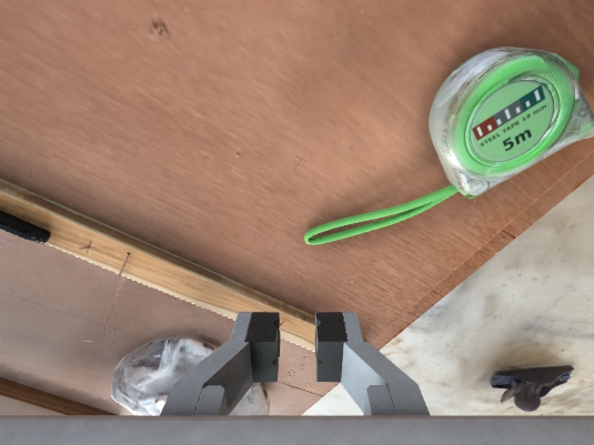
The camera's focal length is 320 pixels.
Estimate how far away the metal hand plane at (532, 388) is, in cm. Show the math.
Actual span ~ 6.7 cm
Endpoints: (531, 367), (534, 410)
Apparent span = sqrt((534 - 531)**2 + (410 - 367)**2) = 43 px
Distance from the camera = focal length * actual span / apparent span = 320 * 6.7 / 43 = 49.9 cm
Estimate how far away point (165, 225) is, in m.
0.222
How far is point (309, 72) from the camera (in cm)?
17.0
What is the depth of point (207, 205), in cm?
21.4
